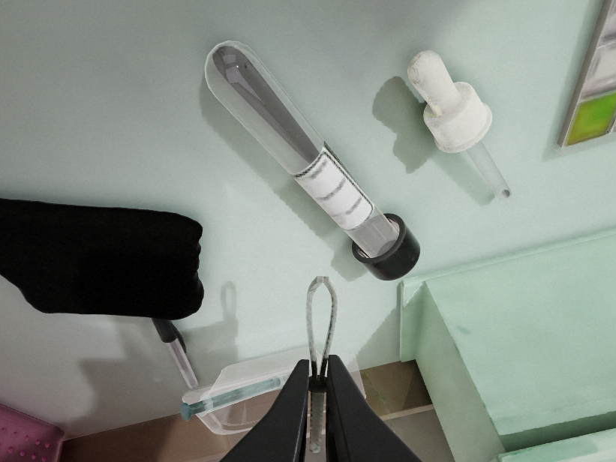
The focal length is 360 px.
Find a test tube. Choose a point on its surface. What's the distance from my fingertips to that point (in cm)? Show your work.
Where the fingertips would meet: at (317, 372), depth ≈ 11.4 cm
Test tube: at (347, 207), depth ≈ 15.8 cm
Ahead = object depth − fingertip depth = 15.8 − 11.4 = 4.4 cm
Right of the fingertips ≈ 1.4 cm
Down from the fingertips ≈ -6.1 cm
Distance = √(ahead² + right² + down²) = √(4.4² + 1.4² + (-6.1)²) = 7.7 cm
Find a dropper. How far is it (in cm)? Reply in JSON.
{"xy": [458, 126], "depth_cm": 13.6}
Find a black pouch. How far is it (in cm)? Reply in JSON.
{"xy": [137, 251], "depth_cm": 16.7}
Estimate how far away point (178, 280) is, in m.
0.179
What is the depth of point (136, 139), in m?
0.143
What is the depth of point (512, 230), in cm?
22.5
